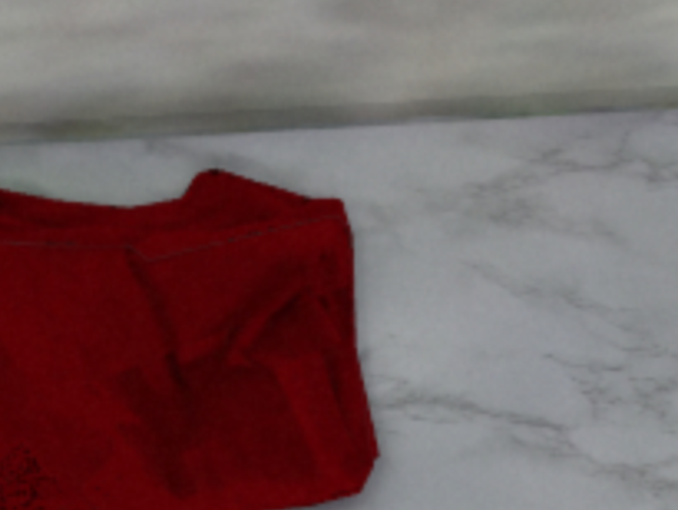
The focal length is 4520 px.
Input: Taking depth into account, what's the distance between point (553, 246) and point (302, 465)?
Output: approx. 0.23 meters
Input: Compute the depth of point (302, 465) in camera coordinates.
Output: approx. 2.64 meters
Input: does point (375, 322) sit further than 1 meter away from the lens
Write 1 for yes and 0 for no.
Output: 1
